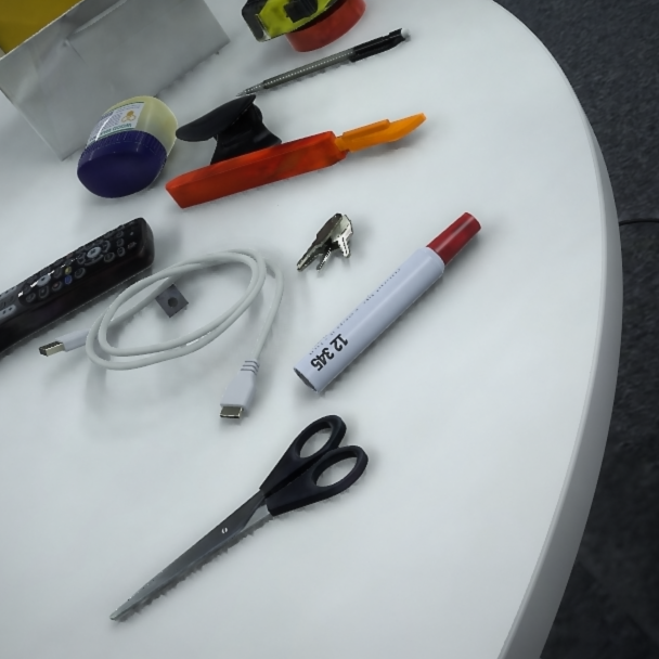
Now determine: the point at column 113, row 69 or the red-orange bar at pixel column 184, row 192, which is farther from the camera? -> The point at column 113, row 69
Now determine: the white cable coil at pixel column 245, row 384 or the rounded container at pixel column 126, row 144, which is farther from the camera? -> The rounded container
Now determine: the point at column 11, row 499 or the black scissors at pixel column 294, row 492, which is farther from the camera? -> The point at column 11, row 499
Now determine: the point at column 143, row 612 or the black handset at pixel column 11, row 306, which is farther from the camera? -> The black handset at pixel column 11, row 306
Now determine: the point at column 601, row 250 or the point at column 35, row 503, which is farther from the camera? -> The point at column 35, row 503
